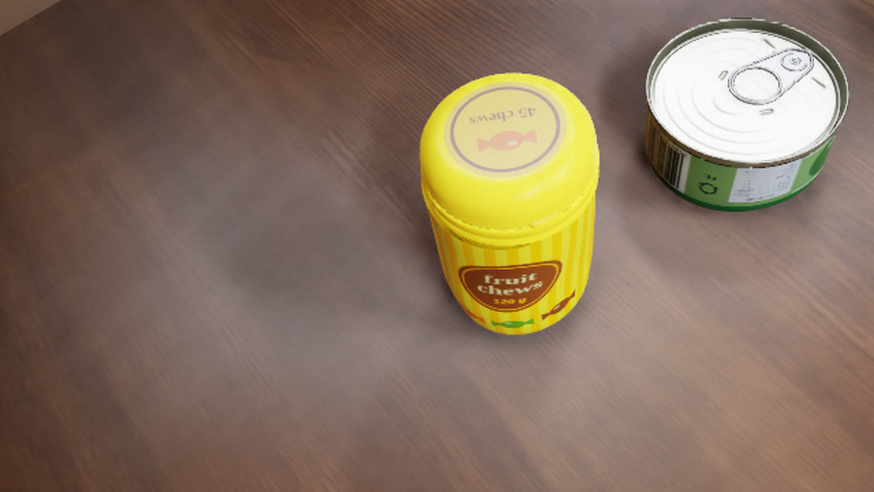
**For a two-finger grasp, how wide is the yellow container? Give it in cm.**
The yellow container: about 5.4 centimeters.

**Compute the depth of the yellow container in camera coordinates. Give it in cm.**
The camera is 23.3 centimeters from the yellow container.

